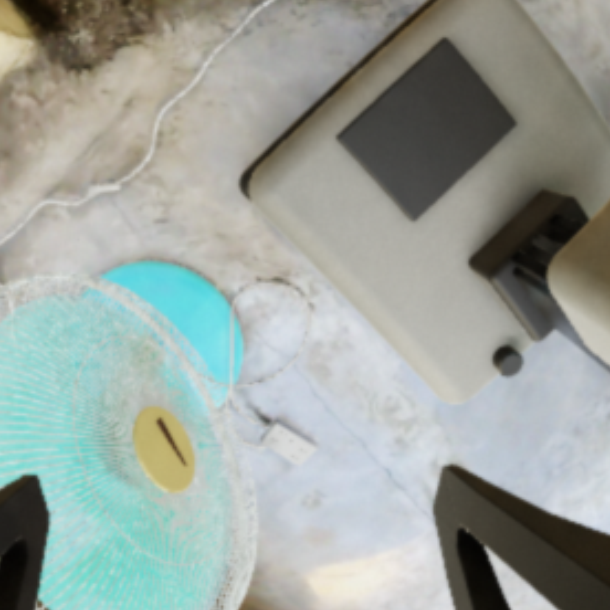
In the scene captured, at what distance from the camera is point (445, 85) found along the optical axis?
2.079 ft

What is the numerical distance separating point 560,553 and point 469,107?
0.668 meters

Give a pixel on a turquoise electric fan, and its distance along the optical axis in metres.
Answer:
(149,425), 0.510 metres

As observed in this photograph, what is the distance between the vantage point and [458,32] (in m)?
0.619

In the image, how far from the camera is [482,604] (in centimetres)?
9.4

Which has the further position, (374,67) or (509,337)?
(509,337)

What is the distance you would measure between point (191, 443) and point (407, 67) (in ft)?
1.712

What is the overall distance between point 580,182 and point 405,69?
0.296 metres

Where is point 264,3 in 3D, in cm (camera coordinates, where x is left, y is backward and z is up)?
(5.4, -76.3, 47.7)

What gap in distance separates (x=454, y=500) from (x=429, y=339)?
659 mm

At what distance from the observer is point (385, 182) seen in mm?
669

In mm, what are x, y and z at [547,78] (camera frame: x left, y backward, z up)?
(-334, -644, 304)

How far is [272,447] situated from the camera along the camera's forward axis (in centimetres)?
99.8

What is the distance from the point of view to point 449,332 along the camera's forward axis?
29.47 inches

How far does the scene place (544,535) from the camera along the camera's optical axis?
7.4 cm

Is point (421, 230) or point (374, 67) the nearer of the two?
point (374, 67)

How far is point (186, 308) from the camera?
0.891 meters

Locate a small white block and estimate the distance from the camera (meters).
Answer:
(288, 447), 1.000 meters

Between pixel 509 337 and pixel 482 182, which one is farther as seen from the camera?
pixel 509 337
